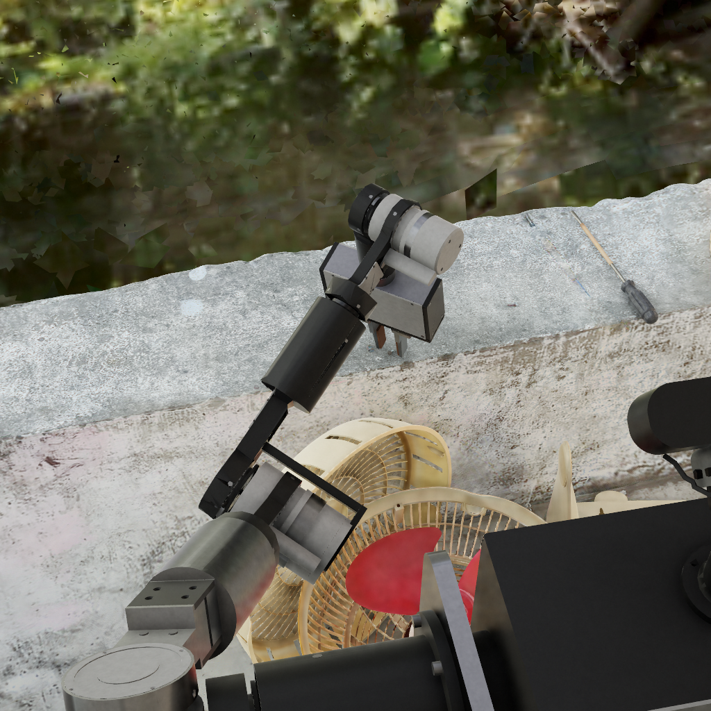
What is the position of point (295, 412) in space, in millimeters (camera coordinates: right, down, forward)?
(-79, 74, 1667)

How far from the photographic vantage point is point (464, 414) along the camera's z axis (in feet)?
5.787

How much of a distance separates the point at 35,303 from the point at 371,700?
972 mm

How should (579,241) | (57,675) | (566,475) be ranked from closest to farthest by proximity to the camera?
(566,475) → (579,241) → (57,675)

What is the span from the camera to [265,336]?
5.530 feet

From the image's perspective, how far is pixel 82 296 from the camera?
5.701 ft

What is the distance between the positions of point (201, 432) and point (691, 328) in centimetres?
68.7

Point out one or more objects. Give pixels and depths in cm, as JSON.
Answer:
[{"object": "black handled screwdriver", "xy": [643, 303], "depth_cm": 170.2}]

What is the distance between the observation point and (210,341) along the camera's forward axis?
5.507 feet

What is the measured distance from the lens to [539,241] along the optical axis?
5.948 ft

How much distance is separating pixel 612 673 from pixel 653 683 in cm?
2.9

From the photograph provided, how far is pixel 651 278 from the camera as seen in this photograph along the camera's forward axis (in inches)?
69.51

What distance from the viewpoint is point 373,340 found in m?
1.681

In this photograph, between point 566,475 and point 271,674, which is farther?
point 566,475

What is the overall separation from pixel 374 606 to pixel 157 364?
1.377ft

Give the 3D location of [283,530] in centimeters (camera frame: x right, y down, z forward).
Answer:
(-7.2, 17.6, 128.2)

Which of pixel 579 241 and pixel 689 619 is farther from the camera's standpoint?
pixel 579 241

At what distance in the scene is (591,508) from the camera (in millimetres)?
1937
